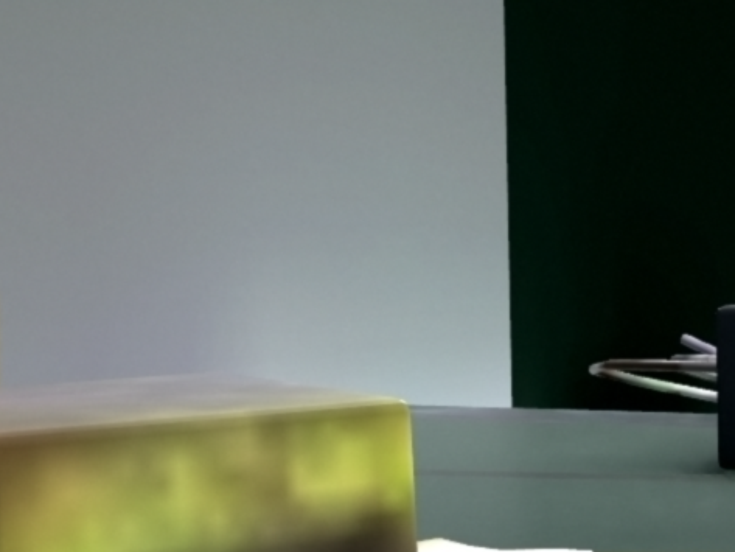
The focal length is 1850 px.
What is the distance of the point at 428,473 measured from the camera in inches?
30.54

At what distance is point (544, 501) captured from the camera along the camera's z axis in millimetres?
682

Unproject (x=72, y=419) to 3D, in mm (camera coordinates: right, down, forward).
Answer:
(-60, 29, 382)

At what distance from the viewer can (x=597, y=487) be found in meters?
0.72

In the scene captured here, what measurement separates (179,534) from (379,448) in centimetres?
5.2

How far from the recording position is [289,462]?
0.40 m

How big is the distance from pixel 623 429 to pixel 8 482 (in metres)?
0.61

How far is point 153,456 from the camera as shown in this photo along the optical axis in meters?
0.38

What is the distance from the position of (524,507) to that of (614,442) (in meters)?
0.22

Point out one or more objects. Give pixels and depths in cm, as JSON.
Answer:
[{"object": "yellow-green carton", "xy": [297, 537], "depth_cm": 39.6}]

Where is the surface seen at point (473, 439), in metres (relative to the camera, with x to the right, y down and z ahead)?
(0.052, 0.080, 0.910)

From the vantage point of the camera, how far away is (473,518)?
64.4 centimetres

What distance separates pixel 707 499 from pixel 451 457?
0.18 meters

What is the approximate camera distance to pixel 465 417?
3.372 ft

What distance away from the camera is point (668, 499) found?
678 mm
